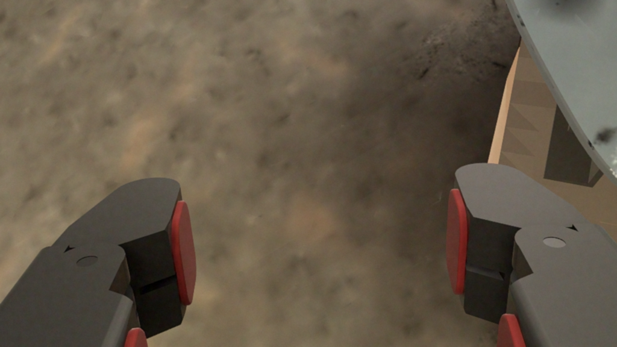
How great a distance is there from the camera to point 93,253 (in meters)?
0.162

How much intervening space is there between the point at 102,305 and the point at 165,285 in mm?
46

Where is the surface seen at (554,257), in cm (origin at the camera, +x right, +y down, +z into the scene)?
(6.7, 2.3, 14.7)

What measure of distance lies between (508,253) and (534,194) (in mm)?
28

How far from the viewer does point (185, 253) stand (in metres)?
0.192

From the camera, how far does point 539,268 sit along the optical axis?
0.468ft

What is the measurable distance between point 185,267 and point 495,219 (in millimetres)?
106

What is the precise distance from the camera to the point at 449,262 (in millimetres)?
206

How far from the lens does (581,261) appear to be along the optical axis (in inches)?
5.71

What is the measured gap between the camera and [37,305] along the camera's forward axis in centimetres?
13.9

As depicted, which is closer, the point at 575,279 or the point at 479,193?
the point at 575,279

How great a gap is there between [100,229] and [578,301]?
5.58 inches

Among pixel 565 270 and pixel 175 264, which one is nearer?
pixel 565 270

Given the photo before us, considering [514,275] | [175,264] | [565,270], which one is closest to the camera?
[565,270]

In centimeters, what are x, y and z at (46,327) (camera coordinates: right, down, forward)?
(-6.3, 3.7, 13.0)

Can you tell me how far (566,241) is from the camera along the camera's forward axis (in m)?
0.154

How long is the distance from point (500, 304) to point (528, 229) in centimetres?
3.2

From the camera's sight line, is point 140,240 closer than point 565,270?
No

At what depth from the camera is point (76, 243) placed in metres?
0.171

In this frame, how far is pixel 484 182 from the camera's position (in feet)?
0.648

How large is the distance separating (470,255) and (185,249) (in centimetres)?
9.8

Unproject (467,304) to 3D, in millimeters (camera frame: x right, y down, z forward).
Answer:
(55, 45, 187)

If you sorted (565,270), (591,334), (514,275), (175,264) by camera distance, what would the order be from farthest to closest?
(175,264), (514,275), (565,270), (591,334)
